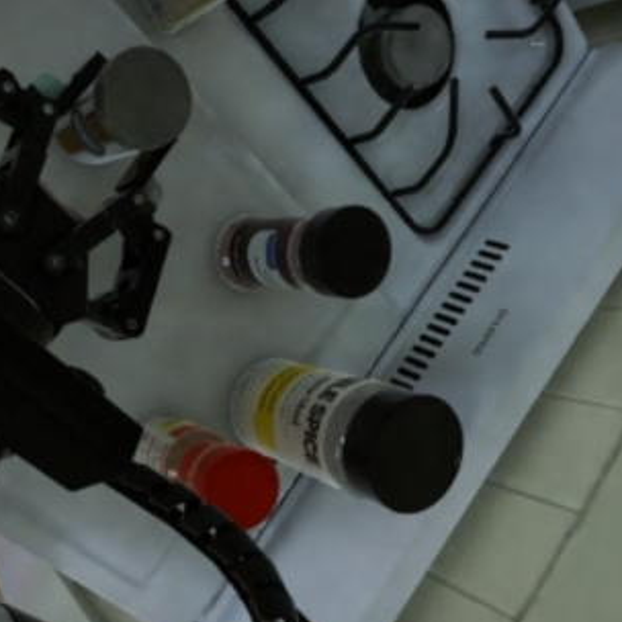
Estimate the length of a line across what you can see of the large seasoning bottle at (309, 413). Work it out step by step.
True span: about 6.4 cm
Opposite edges: (290, 466), (327, 368)
Span in the image = sqrt((327 - 290)^2 + (466 - 368)^2) = 105 px
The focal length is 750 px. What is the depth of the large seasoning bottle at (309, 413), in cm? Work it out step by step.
Depth = focal length * true span / span in the image = 750 * 6.4 / 105 = 45.7 cm
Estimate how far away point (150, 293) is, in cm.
36.5
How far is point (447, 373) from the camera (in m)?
0.568
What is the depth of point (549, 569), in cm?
49.4
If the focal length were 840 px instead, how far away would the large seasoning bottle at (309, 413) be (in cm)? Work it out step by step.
Depth = focal length * true span / span in the image = 840 * 6.4 / 105 = 51.2 cm
